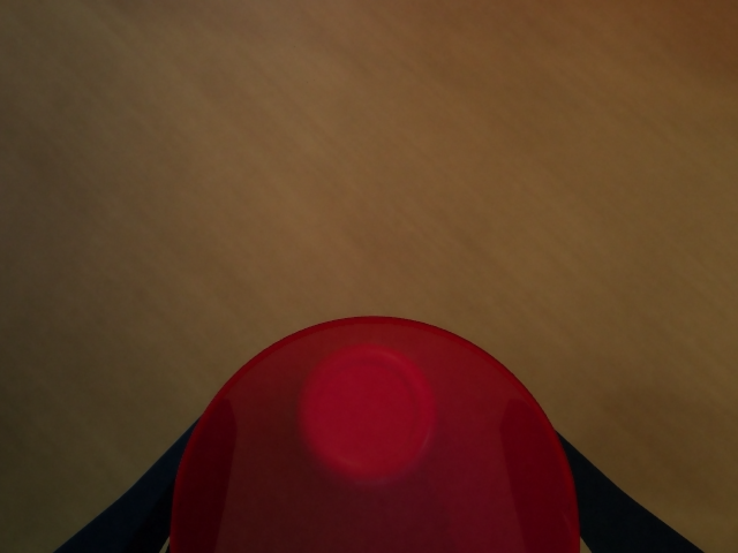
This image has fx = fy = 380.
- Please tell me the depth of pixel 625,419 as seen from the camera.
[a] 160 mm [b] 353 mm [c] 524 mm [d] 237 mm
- d
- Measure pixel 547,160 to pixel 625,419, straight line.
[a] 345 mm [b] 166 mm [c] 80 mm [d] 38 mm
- b
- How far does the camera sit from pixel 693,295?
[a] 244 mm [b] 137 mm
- a
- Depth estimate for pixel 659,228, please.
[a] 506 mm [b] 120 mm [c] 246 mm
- c
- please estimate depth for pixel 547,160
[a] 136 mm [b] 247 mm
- b
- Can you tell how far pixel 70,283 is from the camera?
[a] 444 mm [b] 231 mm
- b
